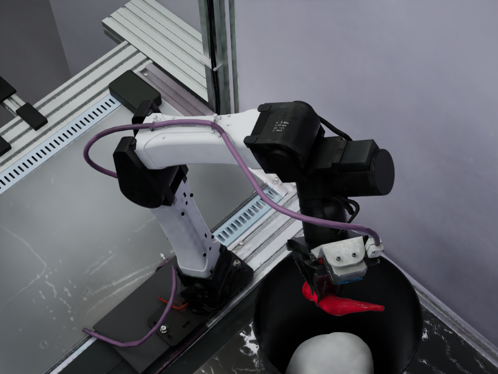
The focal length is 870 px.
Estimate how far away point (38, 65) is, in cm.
287.3
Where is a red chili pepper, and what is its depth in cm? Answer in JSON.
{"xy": [329, 303], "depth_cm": 114.2}
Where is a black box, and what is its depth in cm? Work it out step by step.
Pixel: (127, 84)
Edge pixels: (125, 106), (145, 81)
Apparent size = sqrt((145 - 125)^2 + (106 - 81)^2) = 32 px
True size: about 6.6 cm
Depth = focal length * true size / apparent size = 870 * 6.6 / 32 = 179.4 cm
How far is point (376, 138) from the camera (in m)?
1.406
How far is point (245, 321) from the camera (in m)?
1.521
